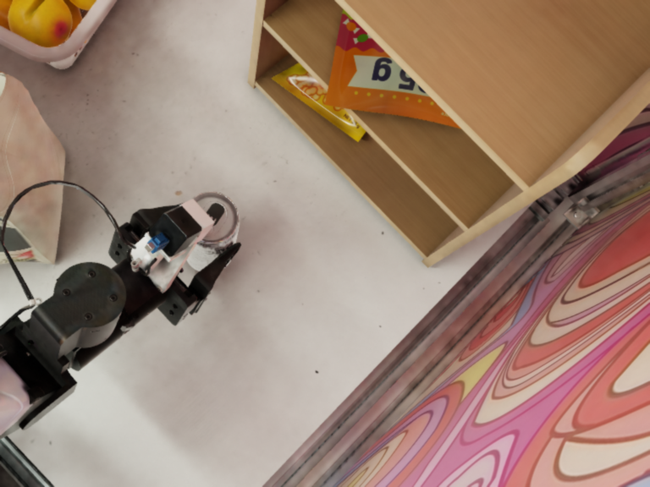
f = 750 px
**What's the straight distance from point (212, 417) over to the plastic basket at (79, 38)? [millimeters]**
438 mm or so.

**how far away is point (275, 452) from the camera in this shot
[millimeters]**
Approximately 844 mm.

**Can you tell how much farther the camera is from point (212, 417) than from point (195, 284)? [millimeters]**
Point (212, 417) is farther by 113 mm.

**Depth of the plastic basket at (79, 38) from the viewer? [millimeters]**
Maybe 799 mm.

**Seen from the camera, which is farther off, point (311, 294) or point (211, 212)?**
Point (311, 294) is the more distant one.

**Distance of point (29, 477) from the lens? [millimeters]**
Looks like 806 mm.

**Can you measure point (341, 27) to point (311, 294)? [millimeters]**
Approximately 308 mm.

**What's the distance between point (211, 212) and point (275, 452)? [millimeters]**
approx 292 mm

